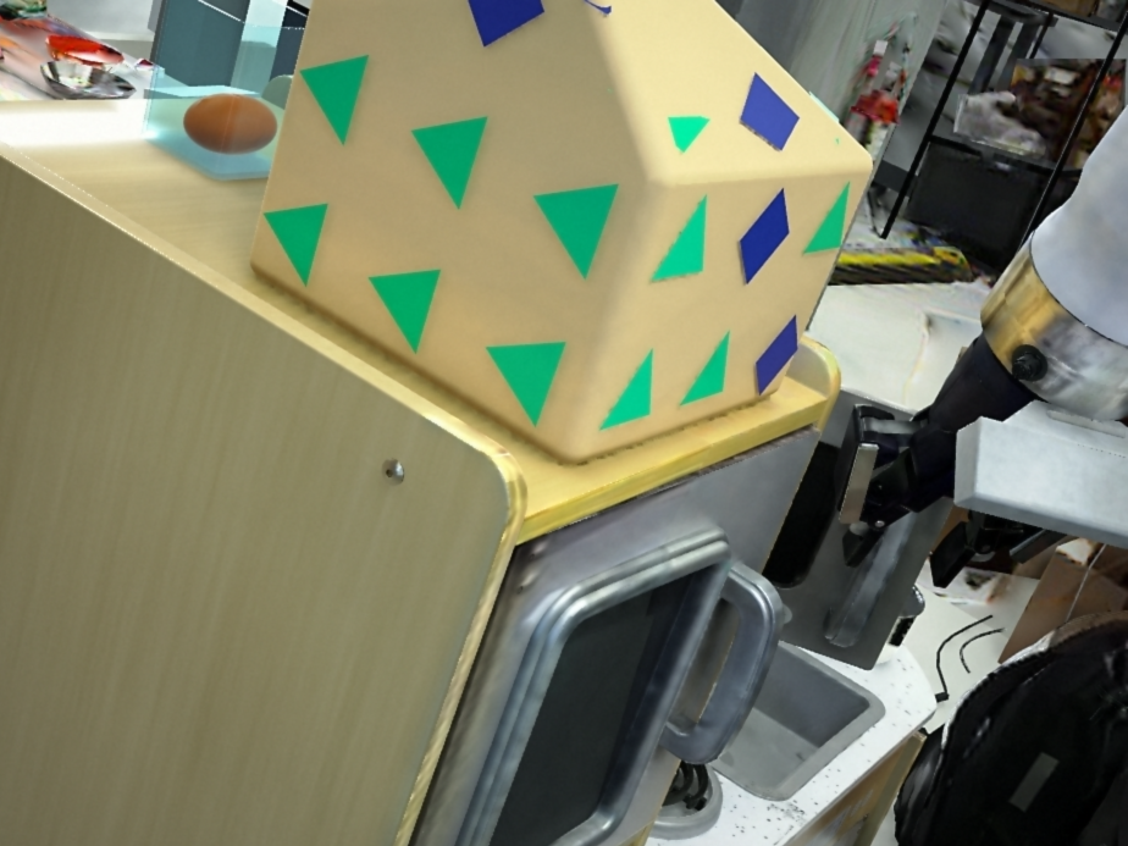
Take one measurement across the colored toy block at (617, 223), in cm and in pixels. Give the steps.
Real size ≈ 24.0 cm
Opposite edges: (290, 86), (815, 306)
Size in pixels = √((815 - 290)² + (306 - 86)²) = 569 px
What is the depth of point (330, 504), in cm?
59.1
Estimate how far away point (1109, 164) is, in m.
0.675
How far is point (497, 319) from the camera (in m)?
0.605
